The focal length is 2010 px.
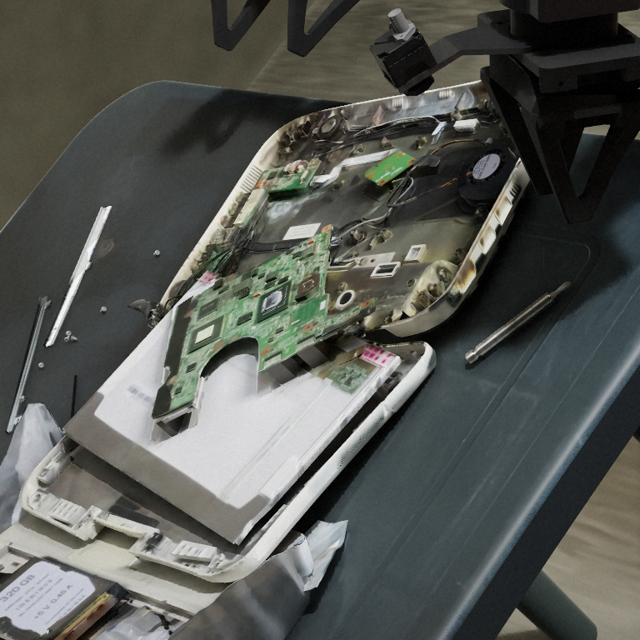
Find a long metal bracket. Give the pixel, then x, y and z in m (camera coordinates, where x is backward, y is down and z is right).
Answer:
(33,333), at (-1.540, 0.011, -0.219)

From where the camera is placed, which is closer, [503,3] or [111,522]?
[503,3]

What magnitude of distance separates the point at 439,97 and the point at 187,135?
11.62 inches

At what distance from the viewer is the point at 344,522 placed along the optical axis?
114.5 cm

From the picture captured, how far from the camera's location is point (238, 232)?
141.1cm

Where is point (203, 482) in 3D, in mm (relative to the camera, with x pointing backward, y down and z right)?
(-1203, 97, -70)

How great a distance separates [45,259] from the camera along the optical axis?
1.61m

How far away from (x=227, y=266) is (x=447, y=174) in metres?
0.18

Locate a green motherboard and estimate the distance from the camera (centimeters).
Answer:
(257, 311), 128.0 centimeters

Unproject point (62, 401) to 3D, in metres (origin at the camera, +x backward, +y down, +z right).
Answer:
(-1.451, 0.059, -0.186)

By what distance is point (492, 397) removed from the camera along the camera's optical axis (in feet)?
3.74

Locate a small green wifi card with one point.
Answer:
[387, 167]

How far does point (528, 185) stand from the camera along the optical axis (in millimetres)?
1243

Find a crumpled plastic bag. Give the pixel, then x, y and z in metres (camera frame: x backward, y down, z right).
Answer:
(270, 598), at (-1.092, 0.152, -0.027)

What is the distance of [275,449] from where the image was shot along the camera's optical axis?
118.3 centimetres

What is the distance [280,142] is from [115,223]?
0.595 ft

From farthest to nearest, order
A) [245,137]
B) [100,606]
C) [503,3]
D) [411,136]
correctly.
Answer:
1. [245,137]
2. [411,136]
3. [100,606]
4. [503,3]

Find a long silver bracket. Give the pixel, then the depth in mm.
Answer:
(100, 223), 1587 mm

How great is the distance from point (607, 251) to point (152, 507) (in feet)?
1.06

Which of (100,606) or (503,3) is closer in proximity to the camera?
(503,3)

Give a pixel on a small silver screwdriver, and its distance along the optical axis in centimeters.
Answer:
(493, 340), 116.3 centimeters

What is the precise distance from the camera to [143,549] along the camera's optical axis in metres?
1.20

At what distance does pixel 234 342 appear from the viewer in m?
1.29
